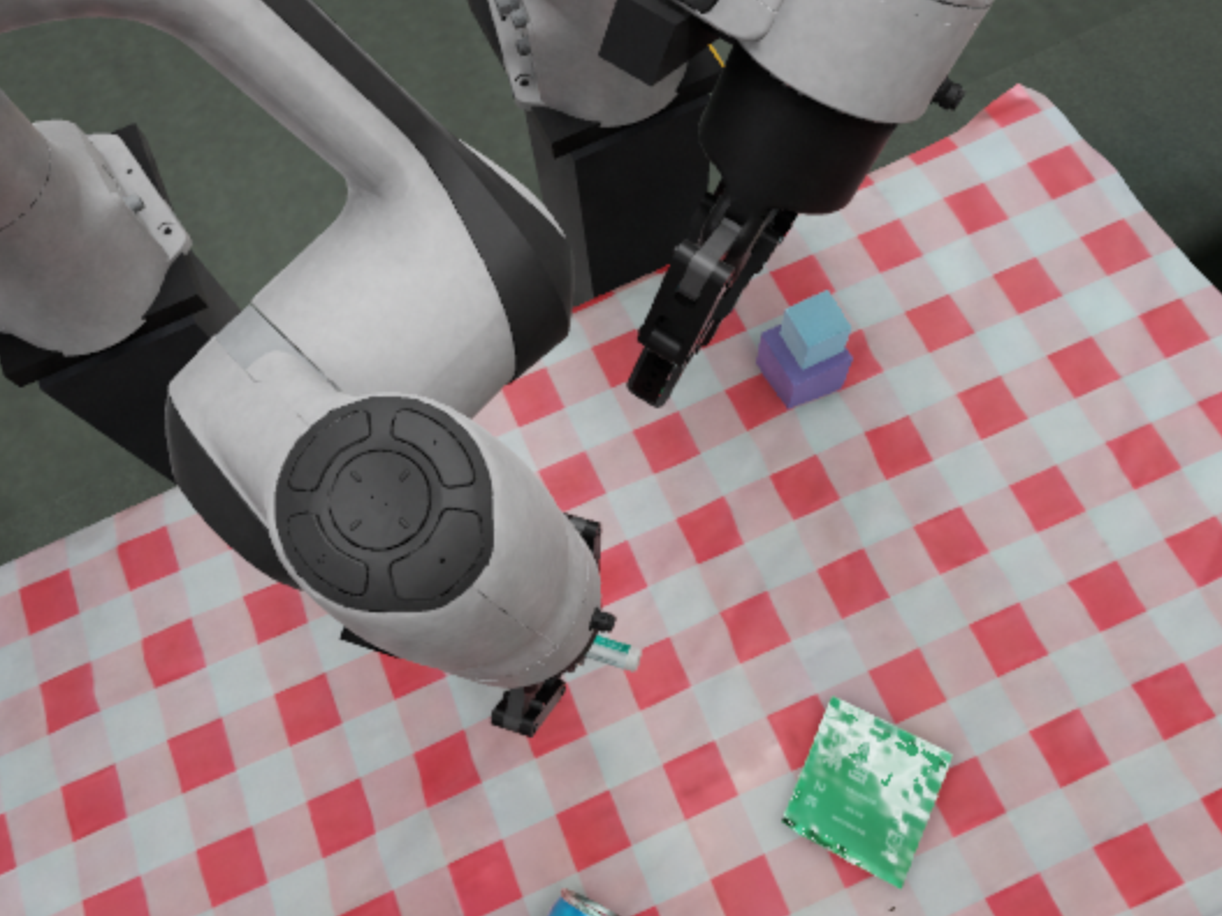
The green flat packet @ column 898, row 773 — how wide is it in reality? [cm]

8.7 centimetres.

